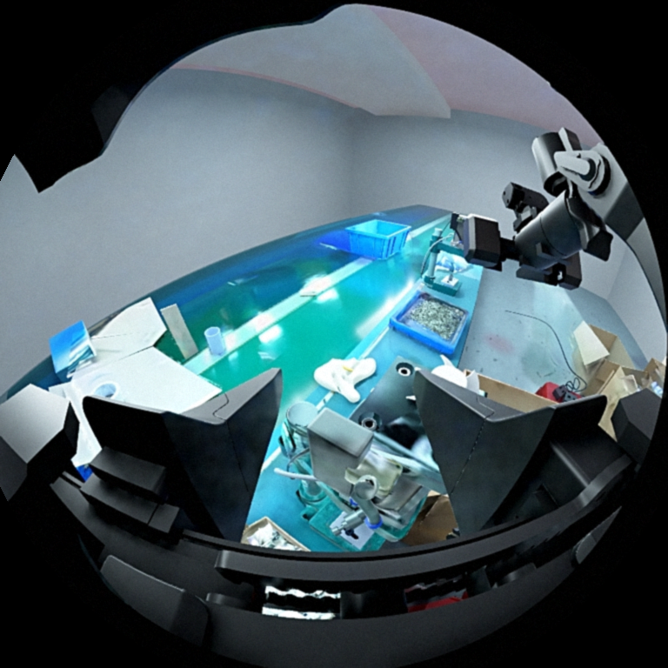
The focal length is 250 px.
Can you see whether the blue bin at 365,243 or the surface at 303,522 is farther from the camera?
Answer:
blue bin at 365,243
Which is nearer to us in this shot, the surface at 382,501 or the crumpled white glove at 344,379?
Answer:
surface at 382,501
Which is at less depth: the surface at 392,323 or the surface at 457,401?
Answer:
surface at 457,401
